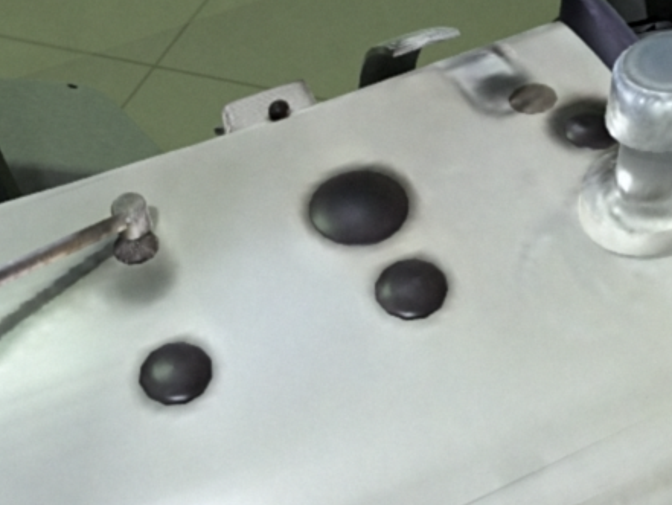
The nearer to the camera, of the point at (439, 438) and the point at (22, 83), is the point at (439, 438).
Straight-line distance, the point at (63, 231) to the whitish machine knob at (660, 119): 0.09 meters.
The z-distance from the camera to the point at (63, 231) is 0.16 meters.
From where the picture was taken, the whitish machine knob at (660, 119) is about 0.13 meters away.
